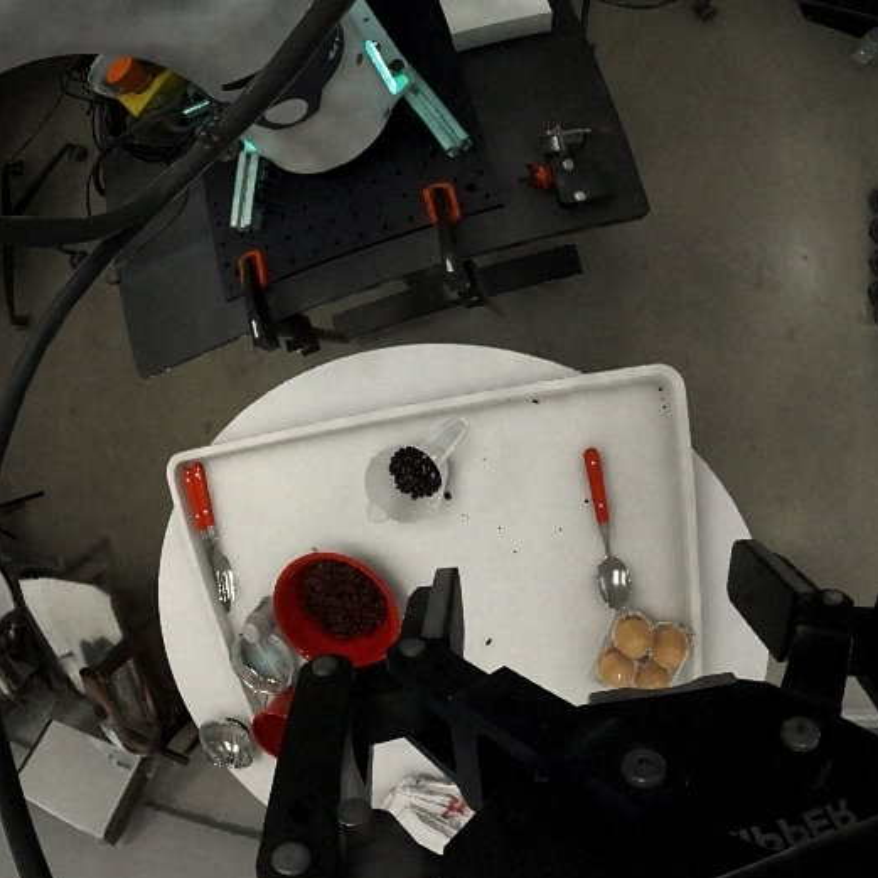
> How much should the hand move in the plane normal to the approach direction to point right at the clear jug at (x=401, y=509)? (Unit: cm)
Left: 11.7 cm / down: 12.7 cm
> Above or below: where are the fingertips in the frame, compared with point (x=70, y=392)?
Below
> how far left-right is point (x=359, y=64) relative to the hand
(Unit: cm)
Left: 13.2 cm
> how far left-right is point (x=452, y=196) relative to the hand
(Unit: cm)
Left: 5.8 cm
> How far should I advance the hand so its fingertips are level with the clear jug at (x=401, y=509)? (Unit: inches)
15.1 in
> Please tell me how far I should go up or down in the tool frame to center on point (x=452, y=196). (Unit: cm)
Up: 19.2 cm
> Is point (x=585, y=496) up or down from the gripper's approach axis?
Down
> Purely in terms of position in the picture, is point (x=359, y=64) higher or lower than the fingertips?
Higher
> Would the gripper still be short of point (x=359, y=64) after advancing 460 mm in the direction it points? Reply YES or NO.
NO
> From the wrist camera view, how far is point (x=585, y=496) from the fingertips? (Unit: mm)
440 mm
